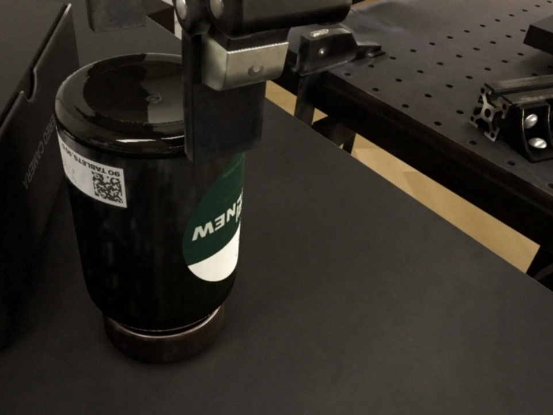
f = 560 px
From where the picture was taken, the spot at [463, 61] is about 50 cm away.
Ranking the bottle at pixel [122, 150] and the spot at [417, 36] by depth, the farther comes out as the spot at [417, 36].
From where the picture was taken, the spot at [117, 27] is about 21 cm away.
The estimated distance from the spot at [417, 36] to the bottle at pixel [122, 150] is 44 cm.
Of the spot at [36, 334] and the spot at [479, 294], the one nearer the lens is the spot at [36, 334].
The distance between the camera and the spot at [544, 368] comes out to 26 cm.
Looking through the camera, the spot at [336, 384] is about 24 cm away.
